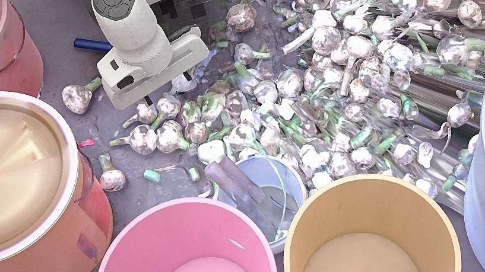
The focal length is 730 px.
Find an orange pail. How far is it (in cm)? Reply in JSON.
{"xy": [333, 260], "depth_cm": 147.8}
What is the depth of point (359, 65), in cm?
149.9
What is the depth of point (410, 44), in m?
1.44
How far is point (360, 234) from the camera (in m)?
1.50
